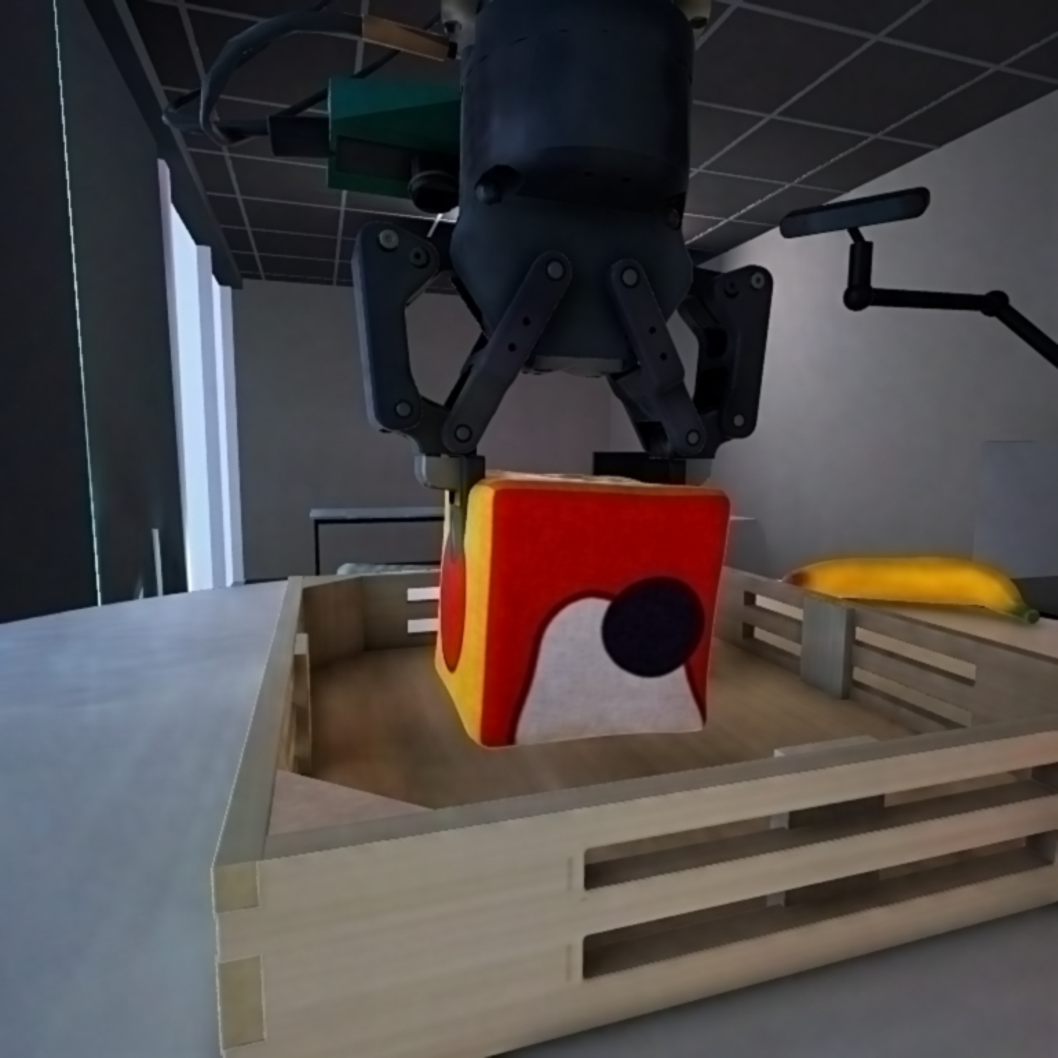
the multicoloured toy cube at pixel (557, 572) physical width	92 millimeters.
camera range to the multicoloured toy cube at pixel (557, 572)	189 millimeters.
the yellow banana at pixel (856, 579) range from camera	581 millimeters.
